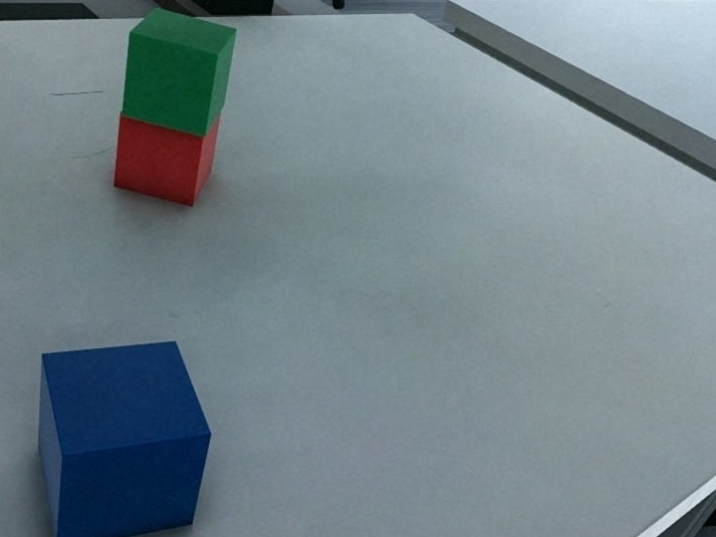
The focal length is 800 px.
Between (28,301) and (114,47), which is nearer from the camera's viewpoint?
(28,301)

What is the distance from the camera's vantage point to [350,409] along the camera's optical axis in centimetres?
38.0

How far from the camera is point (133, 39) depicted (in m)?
0.433

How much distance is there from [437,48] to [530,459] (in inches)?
23.29

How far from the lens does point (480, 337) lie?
0.453 meters

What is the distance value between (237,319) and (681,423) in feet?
0.790

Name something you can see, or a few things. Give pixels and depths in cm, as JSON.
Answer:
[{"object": "red cube", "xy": [177, 171], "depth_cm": 47.8}, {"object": "blue cube", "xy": [129, 407], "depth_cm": 27.9}, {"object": "green cube", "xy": [179, 55], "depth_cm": 43.5}]

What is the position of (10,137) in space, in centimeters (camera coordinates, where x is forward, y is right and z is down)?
(50.5, -22.2, -8.4)

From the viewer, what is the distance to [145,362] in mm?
299

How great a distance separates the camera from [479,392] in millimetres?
413

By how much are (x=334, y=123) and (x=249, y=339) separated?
28.9 cm

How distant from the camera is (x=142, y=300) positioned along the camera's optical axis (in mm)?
406

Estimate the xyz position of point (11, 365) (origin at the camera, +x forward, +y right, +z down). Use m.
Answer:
(0.347, -0.152, 0.043)

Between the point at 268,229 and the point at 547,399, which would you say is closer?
the point at 547,399

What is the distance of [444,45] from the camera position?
890 mm

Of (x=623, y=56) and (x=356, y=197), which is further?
(x=623, y=56)

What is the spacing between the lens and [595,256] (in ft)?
1.861

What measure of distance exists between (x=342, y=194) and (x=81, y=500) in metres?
0.320
